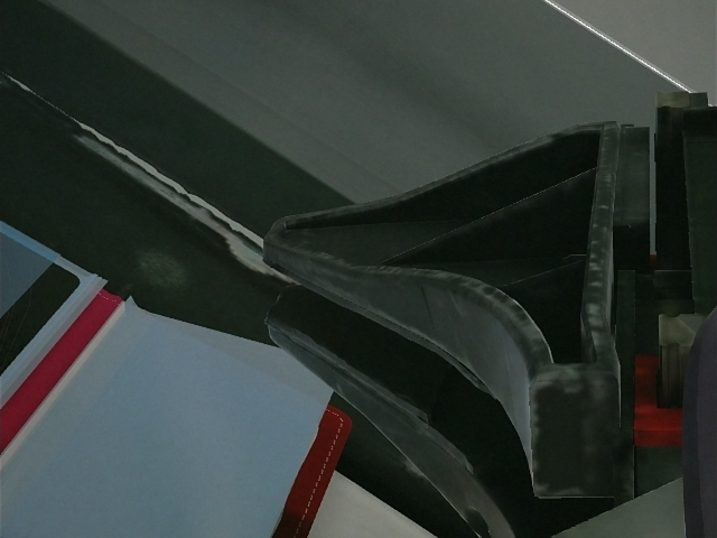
Q: Tell me the distance from the camera to the spot at pixel (667,418). Roughly is fine. Say it as you would aloud.
A: eighteen centimetres
Q: How far does the spot at pixel (362,137) lie from the point of view of this shot? Roughly is fine. Say it as you would aloud.
A: fifty-two centimetres
Q: Which is more close to camera, the spot at pixel (412,184) or the spot at pixel (627,447)?
A: the spot at pixel (627,447)
Q: Less than 89 centimetres from the camera: is that where the spot at pixel (72,55) is? Yes or no?
A: yes
Q: How far off is the spot at pixel (495,322) from whoever took this picture? Roughly is fine. Say it as you would aloud.
A: twenty-one centimetres
Q: At what distance from the camera does the spot at pixel (489,90) appear? Roughly is fine. Say it as you would aloud.
A: sixty-four centimetres
Q: how far is the spot at pixel (412,184) from the spot at pixel (362,137) in real life
Roughly is fine. Say it as you would aloud.
A: three centimetres
Q: What's the straight distance from the spot at pixel (667,418) over to the spot at pixel (72,55)? Roughly is fine. Say it as you would aloud.
A: thirty-three centimetres
